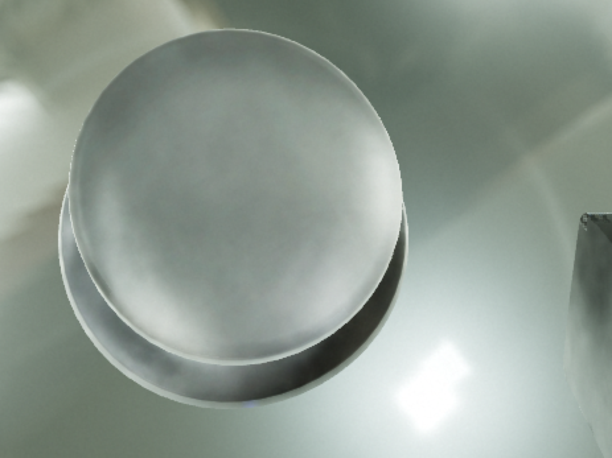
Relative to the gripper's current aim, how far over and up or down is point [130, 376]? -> left: 0.017 metres / down: 0.029 metres
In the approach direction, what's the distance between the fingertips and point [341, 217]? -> 0.005 metres
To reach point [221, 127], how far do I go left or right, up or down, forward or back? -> left: 0.002 metres / up: 0.013 metres / forward: 0.011 metres
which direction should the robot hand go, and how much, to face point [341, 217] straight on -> right: 0.013 metres / up: 0.003 metres
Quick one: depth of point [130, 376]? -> 0.144 metres
